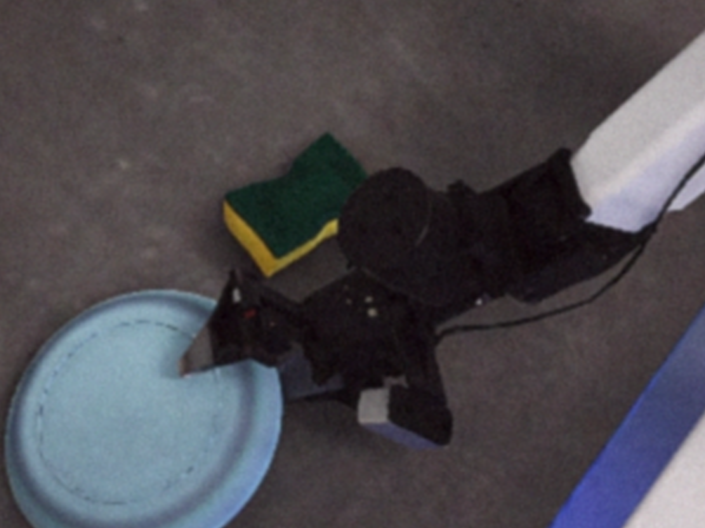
- Report the depth value at the blue plate at (175, 465).
- roughly 97.2 cm
- Tell me how far it is between the blue plate at (175, 465) and point (130, 154).
- roughly 29.3 cm
- How far does point (347, 383) lie from the point of view of this shot?
- roughly 98.9 cm
- Please report the distance between the lens and point (343, 265).
- roughly 111.7 cm
